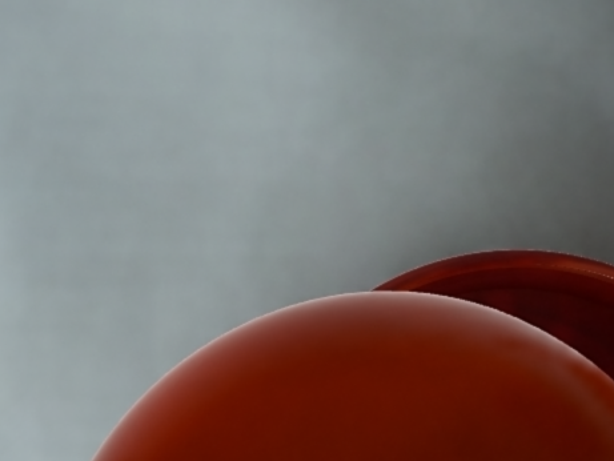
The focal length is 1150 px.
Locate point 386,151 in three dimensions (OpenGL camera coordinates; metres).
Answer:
(0.019, 0.019, -0.271)

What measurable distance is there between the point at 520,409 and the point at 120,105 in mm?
200

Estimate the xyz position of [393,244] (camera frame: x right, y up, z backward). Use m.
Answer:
(0.020, -0.003, -0.268)

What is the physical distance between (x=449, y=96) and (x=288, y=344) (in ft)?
0.624

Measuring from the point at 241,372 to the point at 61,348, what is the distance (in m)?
0.183

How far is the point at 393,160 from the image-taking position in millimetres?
271

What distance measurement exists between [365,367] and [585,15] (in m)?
0.208

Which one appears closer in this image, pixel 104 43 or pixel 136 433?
pixel 136 433

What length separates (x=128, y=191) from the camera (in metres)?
0.269

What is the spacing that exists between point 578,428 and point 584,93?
7.74 inches

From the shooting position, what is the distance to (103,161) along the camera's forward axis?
0.886ft

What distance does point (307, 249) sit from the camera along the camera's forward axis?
0.879ft

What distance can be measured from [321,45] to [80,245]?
7.4 centimetres

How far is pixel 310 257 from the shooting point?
0.268 metres

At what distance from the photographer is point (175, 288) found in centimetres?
26.6

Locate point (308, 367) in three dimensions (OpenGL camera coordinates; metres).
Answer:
(0.000, -0.010, -0.087)

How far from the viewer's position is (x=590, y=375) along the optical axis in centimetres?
9.5

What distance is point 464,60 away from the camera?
274 millimetres

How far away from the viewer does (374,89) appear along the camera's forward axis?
0.896 ft

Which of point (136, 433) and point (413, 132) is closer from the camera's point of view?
point (136, 433)
